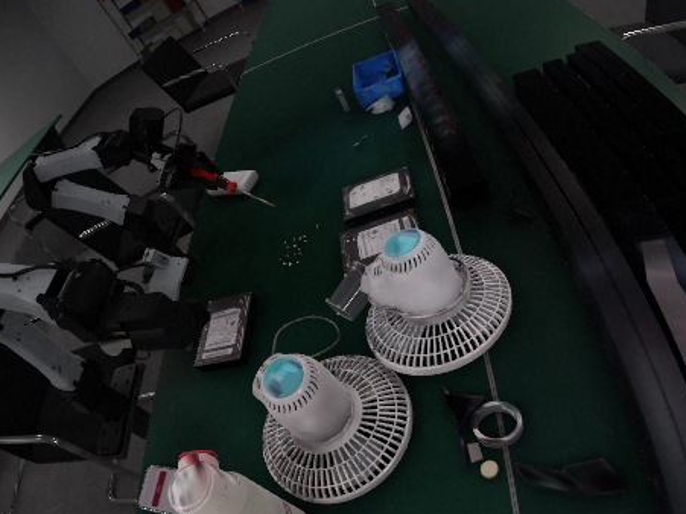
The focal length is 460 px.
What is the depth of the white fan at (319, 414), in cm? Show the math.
Physical span ≈ 20.8 cm
Endpoints: (260, 366), (390, 472)
Span in pixels = √((390 − 260)² + (472 − 366)²) = 168 px
Distance from the camera = focal length × physical span ÷ span in pixels = 460 × 20.8 ÷ 168 = 57.0 cm
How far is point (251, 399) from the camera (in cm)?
73.9
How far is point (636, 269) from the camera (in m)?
0.563
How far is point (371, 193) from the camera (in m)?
0.880
